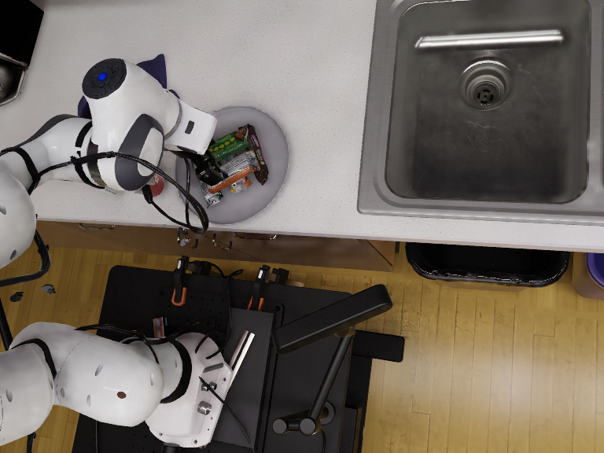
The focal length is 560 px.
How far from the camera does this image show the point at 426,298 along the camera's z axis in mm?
1858

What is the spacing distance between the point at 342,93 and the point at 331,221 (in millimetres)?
270

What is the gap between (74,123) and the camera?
2.660ft

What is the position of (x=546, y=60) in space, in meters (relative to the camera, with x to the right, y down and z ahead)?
(0.512, -0.348, 1.172)

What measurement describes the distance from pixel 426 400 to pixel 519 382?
0.289m

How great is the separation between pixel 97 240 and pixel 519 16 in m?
1.416

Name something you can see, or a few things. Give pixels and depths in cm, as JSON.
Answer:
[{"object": "dark brown snack bar", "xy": [251, 139], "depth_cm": 116.5}]

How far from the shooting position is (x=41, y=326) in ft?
2.795

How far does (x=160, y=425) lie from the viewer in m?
1.067

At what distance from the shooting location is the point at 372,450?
180.5 cm

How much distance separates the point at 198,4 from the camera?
132.2 cm

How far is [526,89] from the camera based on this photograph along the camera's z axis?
3.853ft

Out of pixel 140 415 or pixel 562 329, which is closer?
pixel 140 415

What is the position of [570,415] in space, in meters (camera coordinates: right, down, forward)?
(0.796, 0.560, 1.660)

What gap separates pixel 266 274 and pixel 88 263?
1379 millimetres

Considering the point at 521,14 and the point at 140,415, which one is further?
the point at 521,14

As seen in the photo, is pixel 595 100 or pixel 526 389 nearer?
pixel 595 100

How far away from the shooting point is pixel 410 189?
3.923ft
